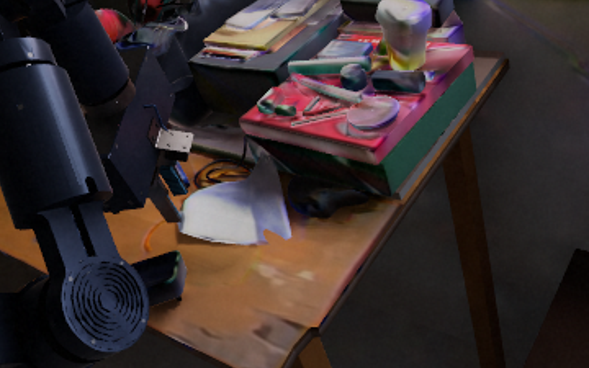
**Question:** Along the camera's optical axis, how much farther is the spot at (208,10) than the pale round disc at (382,108)?
**Answer:** The range offset of the spot at (208,10) beyond the pale round disc at (382,108) is 301mm.

**Question:** Where along the depth axis is the white container at (408,48), counting from the camera?
**Answer:** The photo places the white container at (408,48) at a depth of 788mm.

**Question:** Which is the far one, the spot at (69,355) or the spot at (344,77)?
**Answer:** Of the spot at (69,355) and the spot at (344,77), the camera is farther from the spot at (344,77).

**Question:** the spot at (12,44) further than 300mm from cam
**Answer:** Yes

**Question:** Depth of the carton at (408,152) from the viewer?
**Answer:** The carton at (408,152) is at a depth of 752mm.

